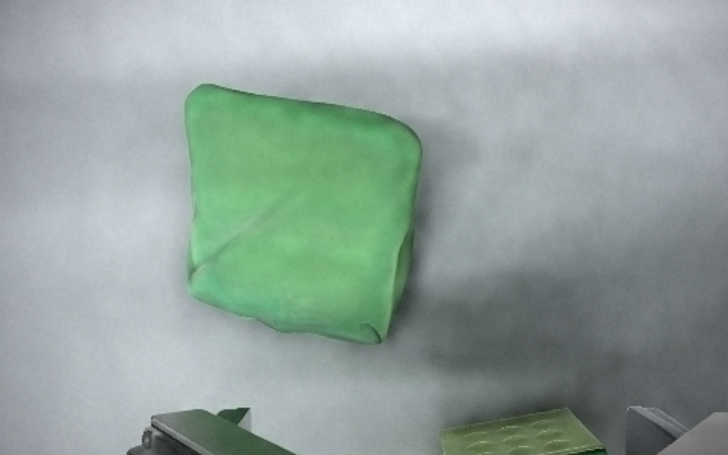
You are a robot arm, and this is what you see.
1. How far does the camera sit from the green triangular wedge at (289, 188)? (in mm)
about 246 mm
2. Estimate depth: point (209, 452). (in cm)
about 9.7 cm
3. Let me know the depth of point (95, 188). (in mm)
about 307 mm
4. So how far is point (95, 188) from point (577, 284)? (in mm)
about 199 mm
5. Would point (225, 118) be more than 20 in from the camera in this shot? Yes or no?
no
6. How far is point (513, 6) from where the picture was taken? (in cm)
about 29.8 cm
